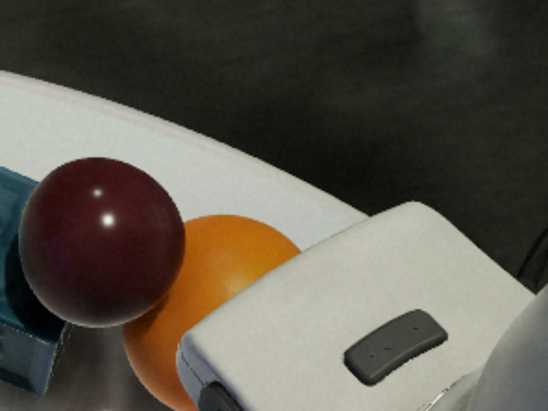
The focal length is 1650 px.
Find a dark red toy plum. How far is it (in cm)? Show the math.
Position in the image: (76, 243)
Opposite edges: (101, 157), (101, 327)
Apparent size = 327 - 157 = 170 px
Actual size ≈ 5.4 cm
Depth = focal length · actual size / apparent size = 1650 · 5.4 / 170 = 52.4 cm
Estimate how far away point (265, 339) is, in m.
0.329
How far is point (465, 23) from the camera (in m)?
1.979
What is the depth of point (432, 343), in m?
0.325
